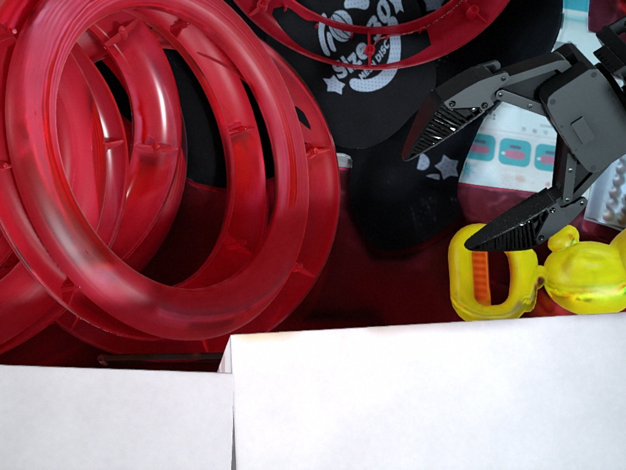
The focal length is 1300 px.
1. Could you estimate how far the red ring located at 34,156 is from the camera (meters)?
0.920
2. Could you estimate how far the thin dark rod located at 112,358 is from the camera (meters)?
1.029
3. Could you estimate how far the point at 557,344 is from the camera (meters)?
0.857
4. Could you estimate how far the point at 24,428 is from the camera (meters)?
0.811
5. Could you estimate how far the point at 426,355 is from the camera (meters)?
0.847
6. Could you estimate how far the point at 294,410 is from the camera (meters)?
0.832
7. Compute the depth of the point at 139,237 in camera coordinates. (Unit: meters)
1.037
